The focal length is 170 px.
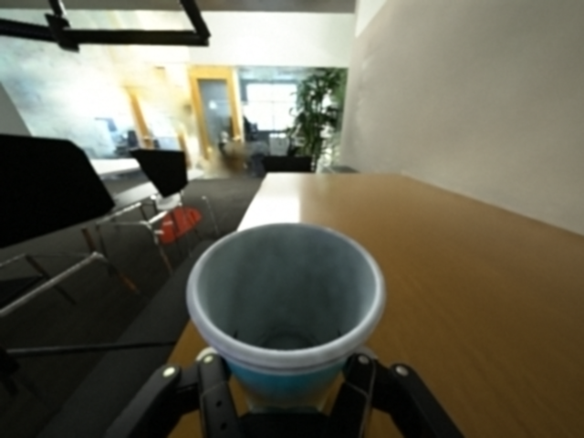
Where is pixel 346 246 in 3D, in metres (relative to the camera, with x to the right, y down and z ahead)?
(0.037, 0.019, 0.116)

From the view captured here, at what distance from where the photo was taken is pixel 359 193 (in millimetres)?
640

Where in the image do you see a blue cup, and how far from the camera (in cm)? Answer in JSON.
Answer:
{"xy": [298, 365], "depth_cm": 5.1}

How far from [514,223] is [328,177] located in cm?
64.2

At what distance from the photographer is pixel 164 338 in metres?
0.864

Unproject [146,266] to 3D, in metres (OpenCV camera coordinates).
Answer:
(-1.151, 0.379, 1.345)

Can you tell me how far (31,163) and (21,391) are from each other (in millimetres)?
989

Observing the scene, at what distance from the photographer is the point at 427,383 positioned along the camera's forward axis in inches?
5.79

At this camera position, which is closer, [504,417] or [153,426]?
[153,426]

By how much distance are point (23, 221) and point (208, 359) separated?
657 mm

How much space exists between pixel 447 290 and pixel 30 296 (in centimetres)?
121.8

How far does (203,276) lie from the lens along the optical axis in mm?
90

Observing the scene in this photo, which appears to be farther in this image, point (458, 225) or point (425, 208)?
point (425, 208)

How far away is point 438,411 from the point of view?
0.241 ft

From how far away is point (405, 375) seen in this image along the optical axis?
8.9cm

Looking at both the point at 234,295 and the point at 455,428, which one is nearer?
the point at 455,428

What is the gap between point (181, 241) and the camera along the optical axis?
5.497ft

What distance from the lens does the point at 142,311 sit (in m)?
1.000
